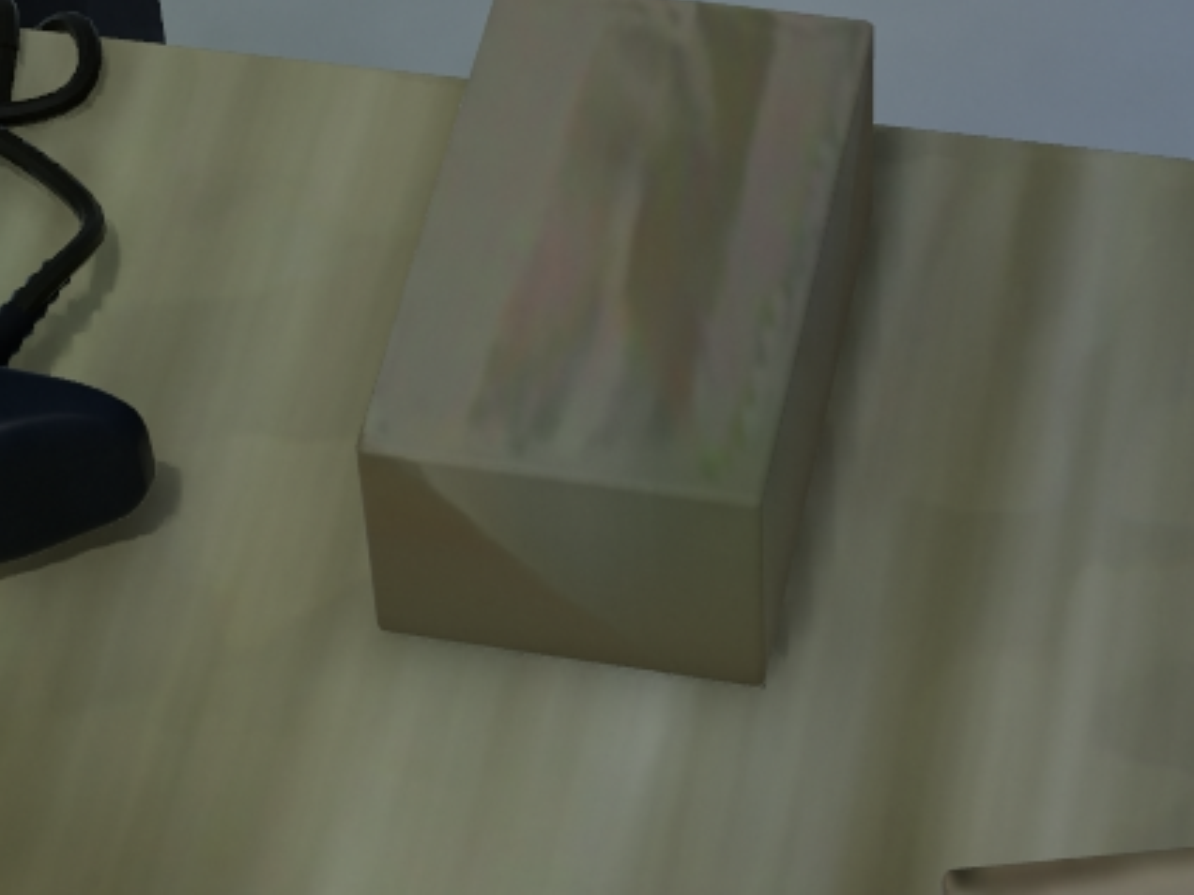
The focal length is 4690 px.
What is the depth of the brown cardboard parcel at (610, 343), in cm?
99.5
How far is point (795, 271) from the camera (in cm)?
92.5
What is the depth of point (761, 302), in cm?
92.0
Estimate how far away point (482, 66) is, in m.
0.97
